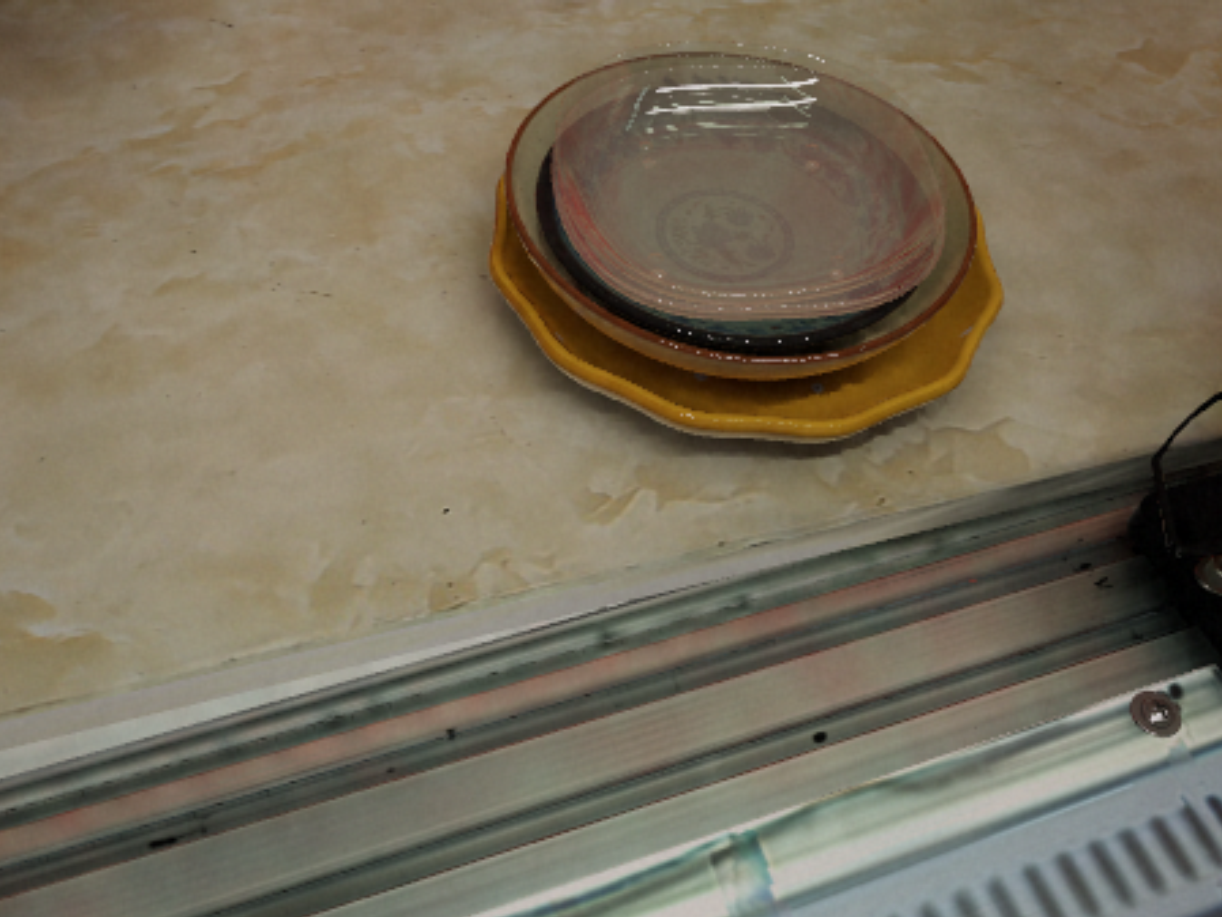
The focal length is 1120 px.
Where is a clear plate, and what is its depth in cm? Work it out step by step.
Position in the image: (676, 205)
Endpoints: (557, 172), (943, 172)
Size in pixels = 943 − 557 = 386 px
Actual size ≈ 14.1 cm
Depth = focal length × actual size / size in pixels = 1120 × 14.1 / 386 = 40.9 cm
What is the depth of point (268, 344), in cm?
41.3
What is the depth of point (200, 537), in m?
0.362
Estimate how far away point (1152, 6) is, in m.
0.604
